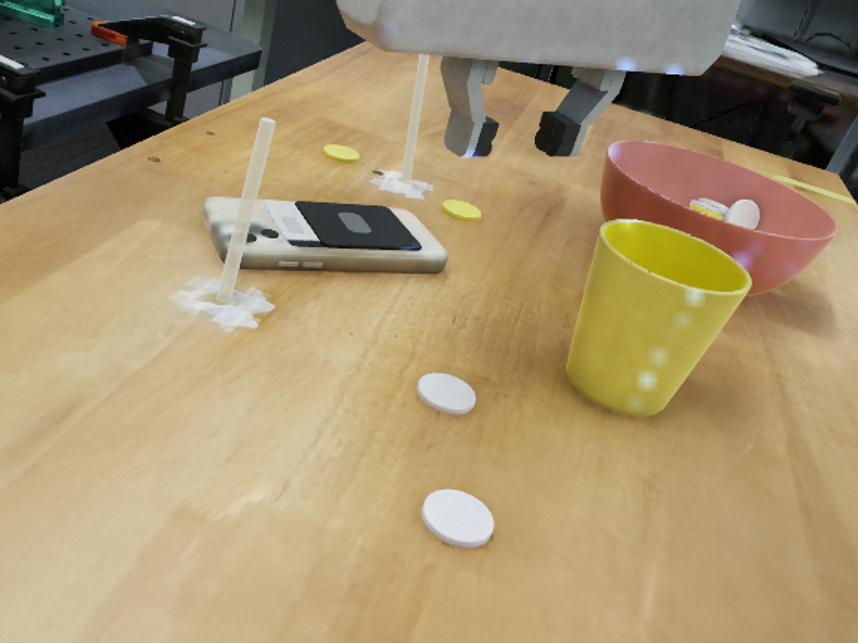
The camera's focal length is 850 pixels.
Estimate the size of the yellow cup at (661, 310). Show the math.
True size ≈ 10.3 cm
Opposite edges: (634, 416), (682, 232)
Size in the image = √((682 − 634)² + (416 − 232)²) = 190 px
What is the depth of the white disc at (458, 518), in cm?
32.9
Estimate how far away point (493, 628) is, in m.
0.30
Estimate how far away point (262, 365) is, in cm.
40.6
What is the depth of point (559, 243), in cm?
63.2
